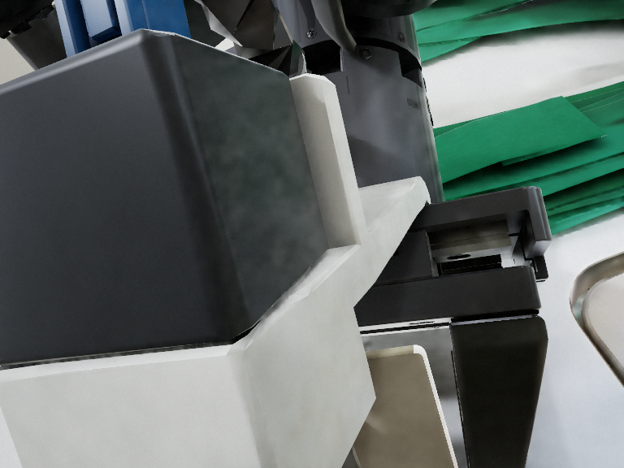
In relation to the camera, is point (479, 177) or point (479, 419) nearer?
point (479, 419)

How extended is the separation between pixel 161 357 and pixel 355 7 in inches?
4.18

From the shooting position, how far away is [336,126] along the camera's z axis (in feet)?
0.195

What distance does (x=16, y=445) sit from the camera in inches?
1.74

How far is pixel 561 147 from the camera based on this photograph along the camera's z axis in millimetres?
184

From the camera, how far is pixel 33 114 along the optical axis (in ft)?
0.115

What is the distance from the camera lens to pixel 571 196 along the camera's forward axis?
0.175 meters

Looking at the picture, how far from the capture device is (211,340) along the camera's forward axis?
3.5 centimetres

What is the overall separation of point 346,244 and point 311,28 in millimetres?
95

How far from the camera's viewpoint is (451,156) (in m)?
0.207

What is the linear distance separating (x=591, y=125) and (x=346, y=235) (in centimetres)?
17.6

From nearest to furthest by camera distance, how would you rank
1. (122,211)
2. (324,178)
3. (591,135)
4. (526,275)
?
(122,211) → (324,178) → (526,275) → (591,135)

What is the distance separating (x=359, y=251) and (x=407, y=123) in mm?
78

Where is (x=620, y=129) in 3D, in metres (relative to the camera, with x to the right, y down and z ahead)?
(0.128, -0.043, 0.185)

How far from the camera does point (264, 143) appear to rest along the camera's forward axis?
0.148 feet

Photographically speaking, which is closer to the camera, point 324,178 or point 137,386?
point 137,386

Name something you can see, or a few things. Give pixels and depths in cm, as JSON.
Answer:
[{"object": "green strip", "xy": [535, 136], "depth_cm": 19.4}]

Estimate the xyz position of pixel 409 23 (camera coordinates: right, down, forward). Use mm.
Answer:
(31, -68, 144)
